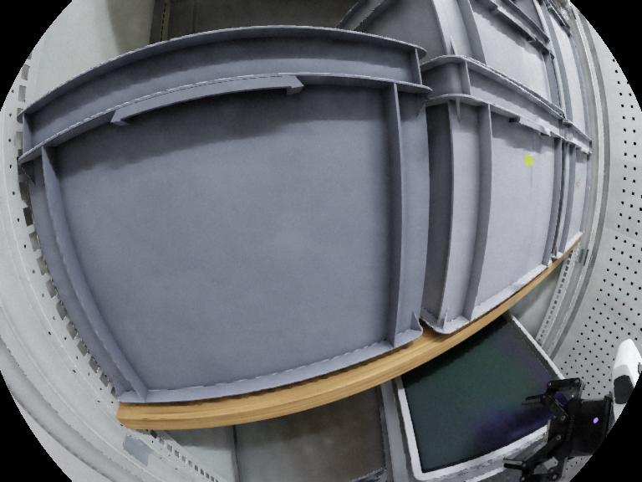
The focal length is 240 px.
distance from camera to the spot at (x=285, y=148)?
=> 0.165 m
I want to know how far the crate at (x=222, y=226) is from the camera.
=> 0.167 m
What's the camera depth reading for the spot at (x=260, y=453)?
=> 0.497 m
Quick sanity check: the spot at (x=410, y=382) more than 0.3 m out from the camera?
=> yes
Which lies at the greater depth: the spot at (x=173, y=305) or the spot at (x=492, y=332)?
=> the spot at (x=492, y=332)
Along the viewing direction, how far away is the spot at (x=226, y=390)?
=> 0.200 m
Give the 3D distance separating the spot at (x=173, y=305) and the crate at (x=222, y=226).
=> 0.084 m
